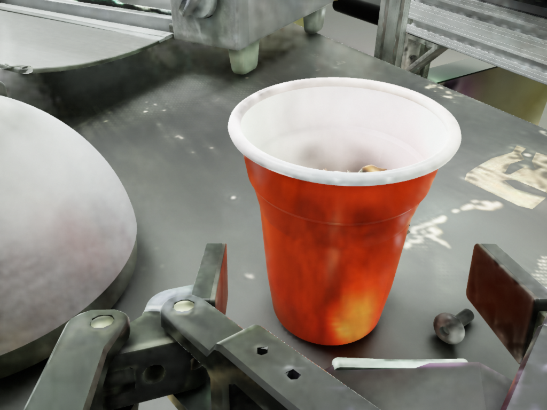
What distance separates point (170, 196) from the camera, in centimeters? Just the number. 29.4
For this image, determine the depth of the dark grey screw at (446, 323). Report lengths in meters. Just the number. 0.195
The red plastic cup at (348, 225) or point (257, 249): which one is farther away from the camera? point (257, 249)
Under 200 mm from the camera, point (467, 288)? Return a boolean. true
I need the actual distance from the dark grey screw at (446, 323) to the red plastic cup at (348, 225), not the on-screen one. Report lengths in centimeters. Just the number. 8.3
